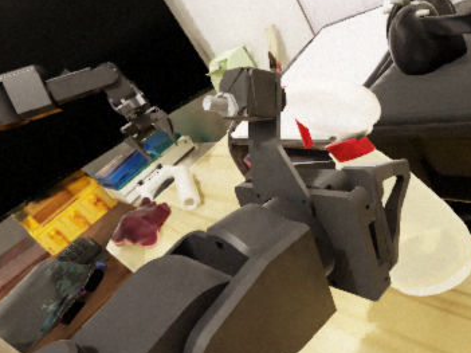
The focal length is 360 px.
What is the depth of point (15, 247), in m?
1.368
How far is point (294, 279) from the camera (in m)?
0.171
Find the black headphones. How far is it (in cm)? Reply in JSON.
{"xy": [416, 44], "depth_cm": 38.1}
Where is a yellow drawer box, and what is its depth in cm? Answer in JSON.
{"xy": [75, 207], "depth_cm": 118.0}
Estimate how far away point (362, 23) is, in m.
0.620
